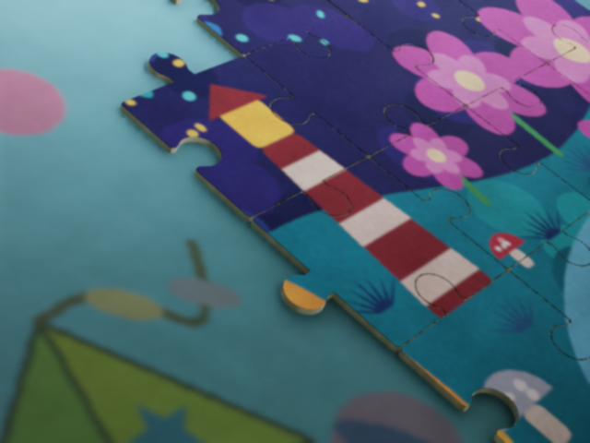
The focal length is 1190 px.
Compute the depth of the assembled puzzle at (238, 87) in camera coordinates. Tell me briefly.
It's about 30.6 centimeters away.
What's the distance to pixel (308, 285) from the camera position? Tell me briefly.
Estimated at 26.1 centimeters.
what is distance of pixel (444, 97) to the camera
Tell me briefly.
Pixel (444, 97) sits about 33.1 centimeters away.
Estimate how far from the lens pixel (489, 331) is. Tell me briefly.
The camera is 26.7 centimeters from pixel (489, 331).
